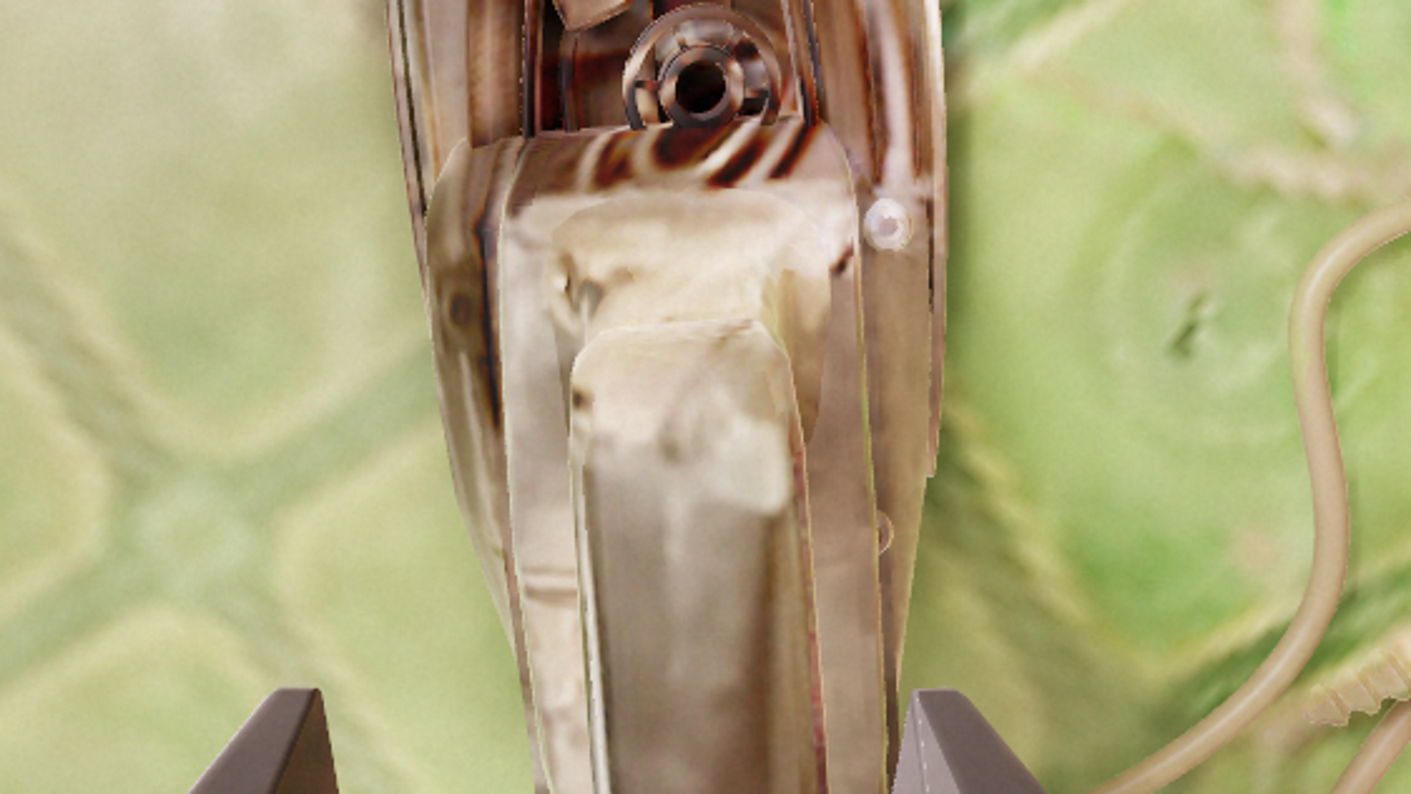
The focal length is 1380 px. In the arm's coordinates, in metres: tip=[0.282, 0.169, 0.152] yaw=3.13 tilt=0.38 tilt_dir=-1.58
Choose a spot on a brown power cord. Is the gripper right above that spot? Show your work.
Brown power cord: pixel (1334, 255)
Spot straight below the gripper: (613, 448)
Error right in the image ≈ 0.141 m
Error up in the image ≈ 0.003 m
Image right, in the arm's axes = (cos(yaw), sin(yaw)) = (cos(3.13), sin(3.13)) = (-1.000, 0.012)
Image up, in the arm's axes = (-sin(yaw), cos(yaw)) = (-0.012, -1.000)
Move = error right · image right + error up · image up = 0.141 · (-1.000, 0.012) + 0.003 · (-0.012, -1.000) = (-0.141, -0.001) m
New position = tip + move = (0.282, 0.169) + (-0.141, -0.001) = (0.141, 0.168) m
Distance to move = √((-0.141)² + (-0.001)²) = 0.141 m
Lined up (within 0.02 m)? 0.141 ≥ 0.02, so no
